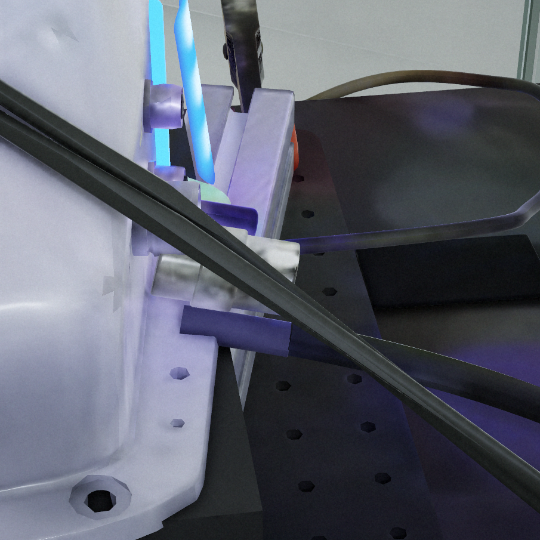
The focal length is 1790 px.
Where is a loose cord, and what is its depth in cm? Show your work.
Location: (474, 388)
Edge pixels: (480, 402), (492, 370)
Apparent span = √((492 − 480)² + (402 − 370)²) = 34 px
Physical span ≈ 1.1 cm
Distance = focal length × physical span ÷ apparent span = 1790 × 1.1 ÷ 34 = 57.9 cm
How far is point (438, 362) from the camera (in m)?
0.551
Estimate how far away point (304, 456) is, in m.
0.597
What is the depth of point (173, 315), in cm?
55.2
